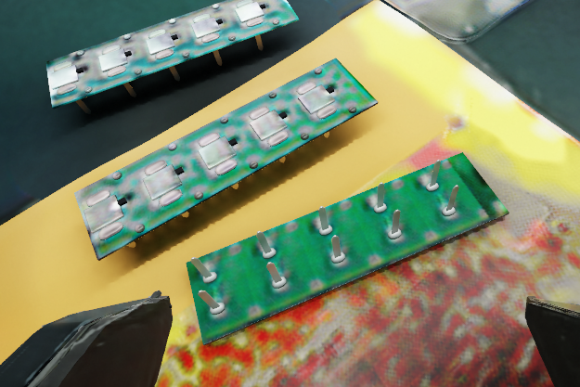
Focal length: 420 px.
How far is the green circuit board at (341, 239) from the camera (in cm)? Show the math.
Physical span: about 15.1 cm
Edge pixels: (194, 303), (483, 178)
Apparent span = sqrt((483 - 194)^2 + (303 - 178)^2) = 315 px
Depth = focal length * physical span / apparent span = 420 * 15.1 / 315 = 20.1 cm
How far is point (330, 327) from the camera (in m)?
0.18
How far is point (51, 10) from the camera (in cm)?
32.9
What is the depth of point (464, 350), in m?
0.18
